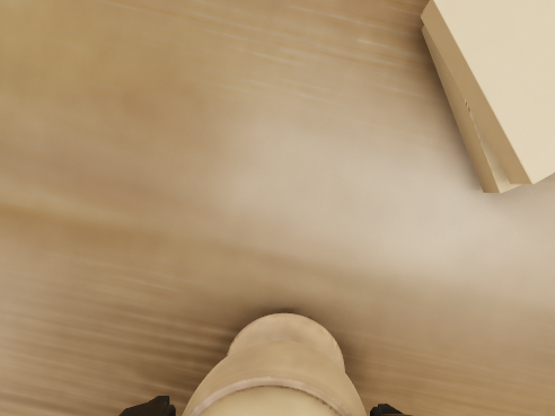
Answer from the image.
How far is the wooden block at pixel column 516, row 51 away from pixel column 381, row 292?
Approximately 8.7cm.
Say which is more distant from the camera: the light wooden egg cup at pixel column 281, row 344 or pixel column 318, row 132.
Pixel column 318, row 132.
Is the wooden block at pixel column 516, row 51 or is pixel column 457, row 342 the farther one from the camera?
Pixel column 457, row 342.
